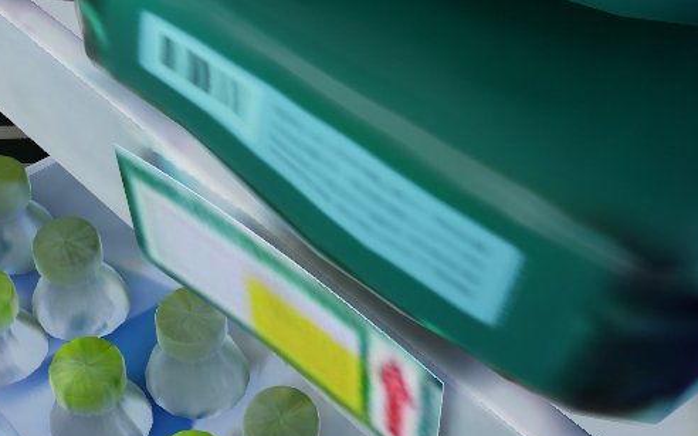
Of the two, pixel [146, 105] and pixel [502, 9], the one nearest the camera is pixel [502, 9].
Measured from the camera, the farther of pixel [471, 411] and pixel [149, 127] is pixel [149, 127].
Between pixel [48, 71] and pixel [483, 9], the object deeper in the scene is pixel [48, 71].
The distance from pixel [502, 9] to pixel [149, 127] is 0.090 m.
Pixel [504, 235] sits 0.161 m from the camera.
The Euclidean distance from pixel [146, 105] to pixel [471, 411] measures 0.104 m.
